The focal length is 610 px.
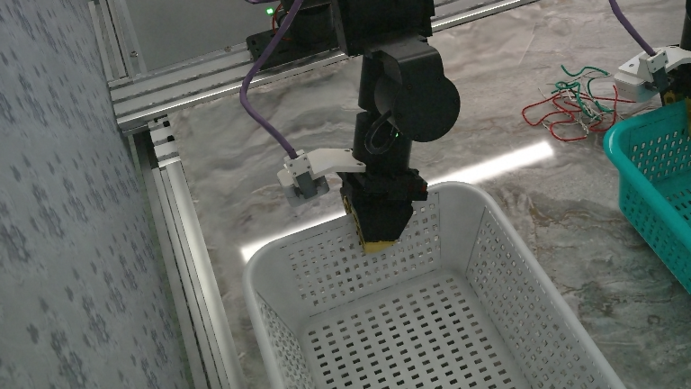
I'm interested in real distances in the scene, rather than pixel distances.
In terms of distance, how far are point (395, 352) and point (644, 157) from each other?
366mm

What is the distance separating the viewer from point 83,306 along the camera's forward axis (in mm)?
433

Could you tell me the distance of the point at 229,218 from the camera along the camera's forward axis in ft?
2.519

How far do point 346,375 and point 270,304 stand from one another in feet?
0.393

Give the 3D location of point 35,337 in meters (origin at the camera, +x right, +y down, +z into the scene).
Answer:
(-0.167, 0.077, 0.330)

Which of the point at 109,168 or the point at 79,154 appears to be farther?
the point at 109,168

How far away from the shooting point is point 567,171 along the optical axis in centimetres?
78.4

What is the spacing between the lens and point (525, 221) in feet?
2.444

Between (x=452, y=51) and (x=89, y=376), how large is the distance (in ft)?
2.304

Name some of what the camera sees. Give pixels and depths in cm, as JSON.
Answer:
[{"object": "white basket", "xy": [266, 306], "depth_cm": 59.0}, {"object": "teal basket", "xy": [631, 133], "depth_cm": 67.5}]

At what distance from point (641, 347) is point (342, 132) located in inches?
17.55

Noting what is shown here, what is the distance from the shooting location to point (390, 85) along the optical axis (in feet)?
1.631

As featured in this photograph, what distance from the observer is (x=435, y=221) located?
2.131 feet

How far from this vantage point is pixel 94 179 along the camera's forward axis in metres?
0.615

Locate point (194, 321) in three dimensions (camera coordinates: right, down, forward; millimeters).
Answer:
(-173, 145, 702)

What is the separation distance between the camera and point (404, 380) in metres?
0.612

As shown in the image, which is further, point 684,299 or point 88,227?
point 684,299
